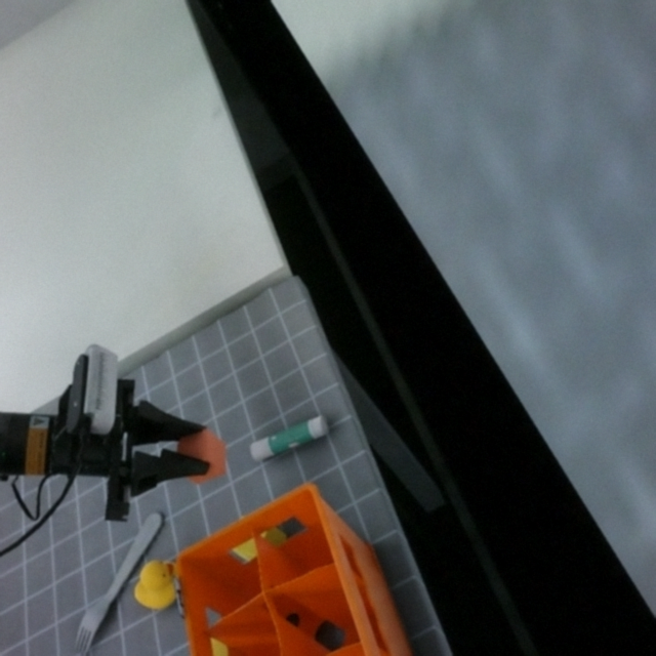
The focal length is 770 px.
- whether the orange-red block seen at (210, 444) is farther from the viewer than the orange cutlery holder seen at (319, 572)
Answer yes or no.
- Yes.
- Of the grey fork seen at (86, 623) and the point at (346, 342), which has the smaller depth?
- The grey fork seen at (86, 623).
- Distance of the point at (203, 618) from the lens (cm)? A rough figure will do.
- 63 centimetres.
- Tell me how far it is between the orange-red block seen at (210, 444) and the orange cutlery holder seen at (319, 572). Give it in cm. A rough figure will do.
- 20 centimetres.
